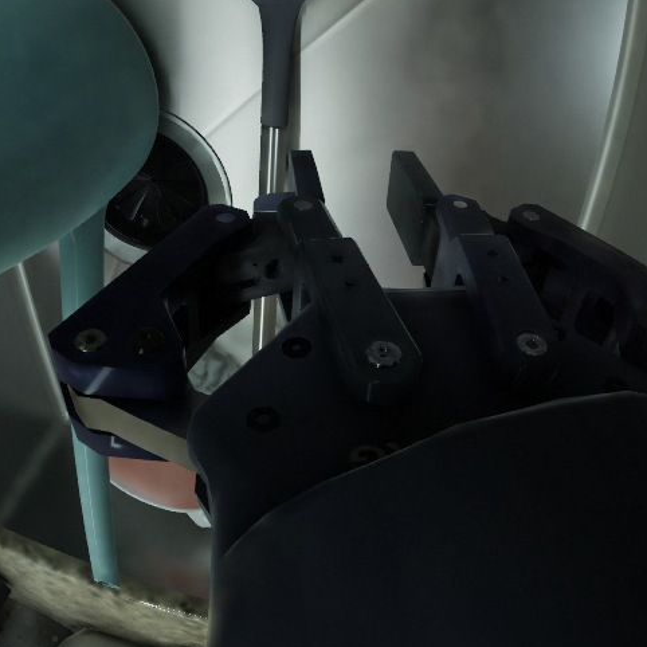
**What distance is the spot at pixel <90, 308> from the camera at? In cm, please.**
approximately 8.9 cm

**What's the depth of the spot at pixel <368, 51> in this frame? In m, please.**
approximately 0.236 m

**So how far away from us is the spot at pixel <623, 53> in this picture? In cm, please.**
approximately 21.5 cm

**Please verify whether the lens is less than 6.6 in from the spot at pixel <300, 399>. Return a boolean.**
true

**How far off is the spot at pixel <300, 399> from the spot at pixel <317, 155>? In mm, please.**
approximately 220 mm

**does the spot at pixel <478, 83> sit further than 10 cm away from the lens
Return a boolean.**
true

